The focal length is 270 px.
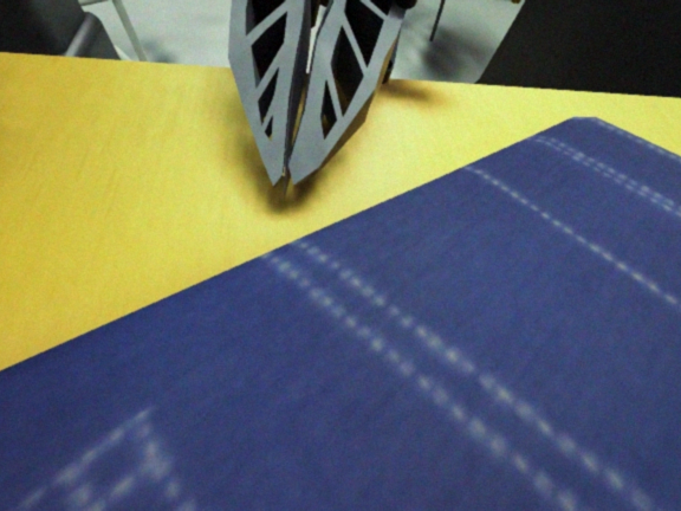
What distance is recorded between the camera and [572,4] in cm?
64.9

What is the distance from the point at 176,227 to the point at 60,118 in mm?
77

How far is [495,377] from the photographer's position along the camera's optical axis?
45 millimetres

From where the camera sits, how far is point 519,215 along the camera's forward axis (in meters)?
0.070

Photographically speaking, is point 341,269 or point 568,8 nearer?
point 341,269

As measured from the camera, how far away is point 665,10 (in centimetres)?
50.4

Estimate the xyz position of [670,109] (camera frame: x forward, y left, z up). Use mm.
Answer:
(186, -211, 94)

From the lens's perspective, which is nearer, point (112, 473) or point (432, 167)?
point (112, 473)

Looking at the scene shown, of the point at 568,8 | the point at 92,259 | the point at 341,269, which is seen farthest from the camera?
the point at 568,8

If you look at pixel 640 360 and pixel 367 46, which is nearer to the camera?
pixel 640 360

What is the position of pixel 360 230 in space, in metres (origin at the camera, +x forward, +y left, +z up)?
(0.063, -0.004, 0.006)

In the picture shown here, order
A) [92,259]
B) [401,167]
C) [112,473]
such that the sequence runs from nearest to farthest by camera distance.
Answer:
[112,473] < [92,259] < [401,167]

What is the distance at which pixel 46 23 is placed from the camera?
26.5 centimetres

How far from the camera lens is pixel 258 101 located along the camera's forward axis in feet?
0.275

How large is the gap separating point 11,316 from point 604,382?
14.1 centimetres

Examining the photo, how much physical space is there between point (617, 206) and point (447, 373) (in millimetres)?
69

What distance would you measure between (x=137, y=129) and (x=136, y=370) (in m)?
0.114

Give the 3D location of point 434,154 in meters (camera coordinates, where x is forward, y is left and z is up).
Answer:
(0.133, -0.044, 0.048)

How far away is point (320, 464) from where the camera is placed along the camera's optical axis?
0.037m

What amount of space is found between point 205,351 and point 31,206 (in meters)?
0.102

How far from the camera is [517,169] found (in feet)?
0.266

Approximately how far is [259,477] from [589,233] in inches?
3.30

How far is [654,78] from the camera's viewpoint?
0.525m
